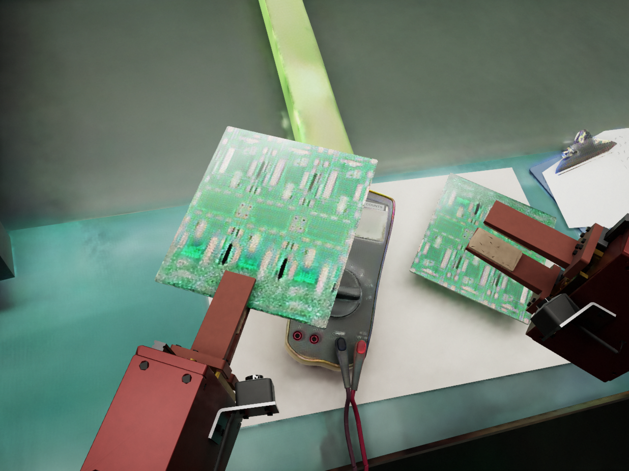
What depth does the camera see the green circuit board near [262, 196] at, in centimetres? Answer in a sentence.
Seen from the camera, the green circuit board near [262, 196] lies at a depth of 44.6 centimeters.
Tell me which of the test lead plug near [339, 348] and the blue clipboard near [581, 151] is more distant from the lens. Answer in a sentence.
Of the pair the test lead plug near [339, 348] and the blue clipboard near [581, 151], the one farther out is the blue clipboard.
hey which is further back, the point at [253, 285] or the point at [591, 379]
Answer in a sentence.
Of the two, the point at [253, 285] and the point at [591, 379], the farther is the point at [591, 379].
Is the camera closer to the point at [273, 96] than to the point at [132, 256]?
No
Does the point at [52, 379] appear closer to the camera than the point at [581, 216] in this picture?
Yes
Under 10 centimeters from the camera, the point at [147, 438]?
No
